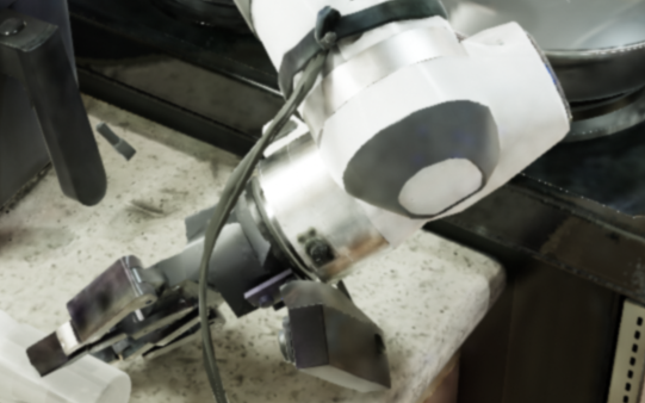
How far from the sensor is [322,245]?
1026 mm

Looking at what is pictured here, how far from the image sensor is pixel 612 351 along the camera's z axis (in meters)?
1.22

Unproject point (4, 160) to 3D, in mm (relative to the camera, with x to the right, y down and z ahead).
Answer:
(-221, -29, 1223)

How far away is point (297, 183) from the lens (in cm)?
103.0

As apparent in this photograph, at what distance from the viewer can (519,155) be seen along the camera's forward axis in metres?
1.02

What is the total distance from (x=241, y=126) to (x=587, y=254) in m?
0.28

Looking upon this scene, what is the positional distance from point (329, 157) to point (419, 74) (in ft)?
0.23

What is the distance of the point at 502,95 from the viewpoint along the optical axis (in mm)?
971

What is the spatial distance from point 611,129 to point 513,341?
16.4 cm

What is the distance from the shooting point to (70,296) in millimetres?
1193

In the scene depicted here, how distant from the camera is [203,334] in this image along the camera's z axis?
99.3 centimetres

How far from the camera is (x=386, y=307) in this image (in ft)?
3.89

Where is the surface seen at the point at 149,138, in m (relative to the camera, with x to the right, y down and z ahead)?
(-0.129, -0.047, 1.323)

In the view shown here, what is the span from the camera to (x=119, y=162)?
130.1cm

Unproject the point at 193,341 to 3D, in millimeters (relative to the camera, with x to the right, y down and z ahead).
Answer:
(-84, 92, 1160)

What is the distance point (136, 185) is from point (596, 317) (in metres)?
0.34
